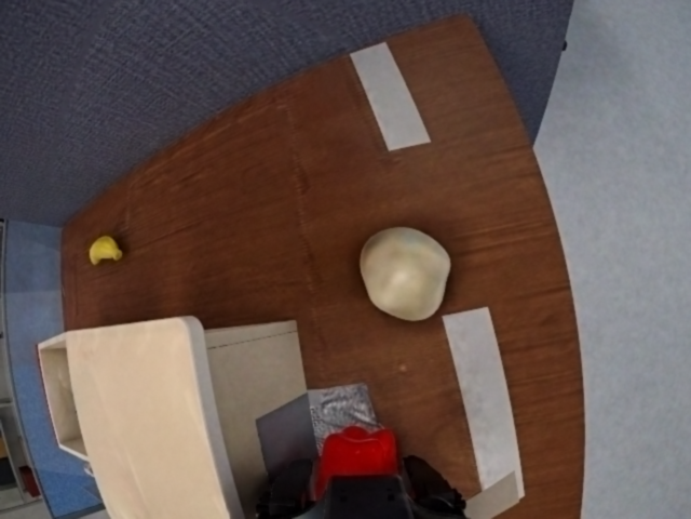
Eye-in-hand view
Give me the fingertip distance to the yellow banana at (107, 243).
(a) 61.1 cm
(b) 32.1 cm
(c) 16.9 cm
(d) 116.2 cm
b
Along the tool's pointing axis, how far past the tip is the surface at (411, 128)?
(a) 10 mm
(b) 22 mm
a
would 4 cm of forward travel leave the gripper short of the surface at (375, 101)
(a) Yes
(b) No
b
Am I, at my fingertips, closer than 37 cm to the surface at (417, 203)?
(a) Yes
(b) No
a
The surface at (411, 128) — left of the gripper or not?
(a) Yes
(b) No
b
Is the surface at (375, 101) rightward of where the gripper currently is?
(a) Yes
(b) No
a
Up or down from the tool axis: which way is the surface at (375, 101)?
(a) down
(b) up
b
